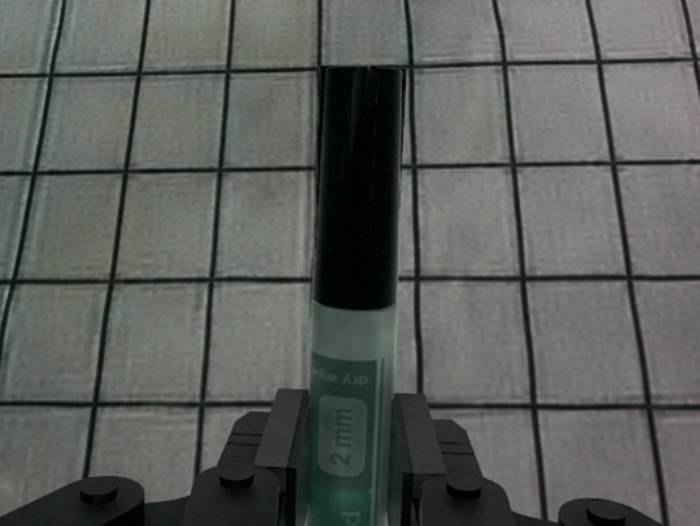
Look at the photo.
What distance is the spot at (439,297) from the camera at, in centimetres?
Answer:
28.6 cm from the camera.
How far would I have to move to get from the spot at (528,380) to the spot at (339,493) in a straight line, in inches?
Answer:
I'd say 5.5 in.
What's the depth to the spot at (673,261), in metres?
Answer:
Looks like 0.288 m.
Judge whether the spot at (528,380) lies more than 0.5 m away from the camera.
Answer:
No
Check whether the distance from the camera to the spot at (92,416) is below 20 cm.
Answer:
No
